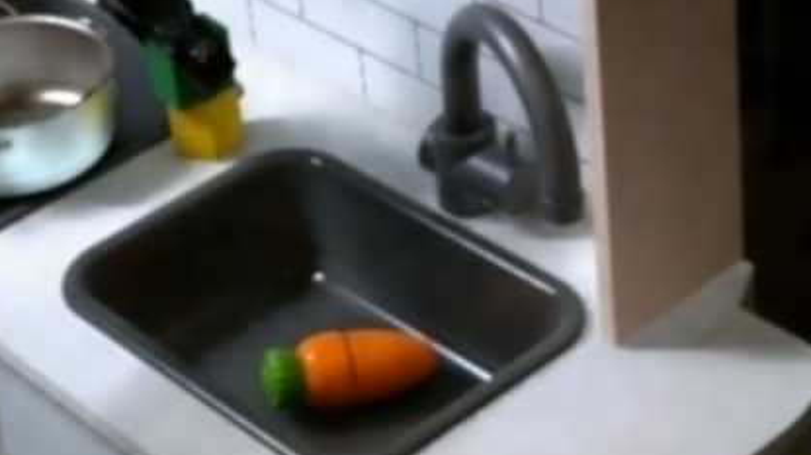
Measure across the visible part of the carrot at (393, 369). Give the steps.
Actual size ≈ 3.0 cm
Opposite edges: (388, 332), (397, 392)
Apparent size = √((397 - 388)² + (392 - 332)²) = 61 px
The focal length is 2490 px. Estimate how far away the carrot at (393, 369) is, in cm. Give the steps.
Depth = focal length × actual size / apparent size = 2490 × 3.0 / 61 = 122.5 cm
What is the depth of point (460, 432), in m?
1.157
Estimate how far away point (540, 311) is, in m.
1.244
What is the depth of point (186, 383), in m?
1.207
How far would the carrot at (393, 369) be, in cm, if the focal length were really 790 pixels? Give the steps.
Depth = focal length × actual size / apparent size = 790 × 3.0 / 61 = 38.9 cm
